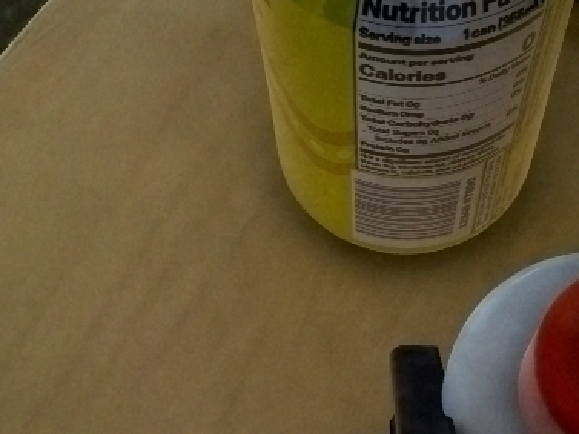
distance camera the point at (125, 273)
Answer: About 29.6 cm.
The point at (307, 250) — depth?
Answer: About 29.6 cm.
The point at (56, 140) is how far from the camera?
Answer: About 31.4 cm.
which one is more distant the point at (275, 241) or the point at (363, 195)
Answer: The point at (275, 241).
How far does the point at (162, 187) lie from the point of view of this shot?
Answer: About 30.6 cm.
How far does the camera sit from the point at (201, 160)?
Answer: About 30.9 cm.
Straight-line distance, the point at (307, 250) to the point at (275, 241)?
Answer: About 0.9 cm.
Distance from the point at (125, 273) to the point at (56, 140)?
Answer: About 4.5 cm.
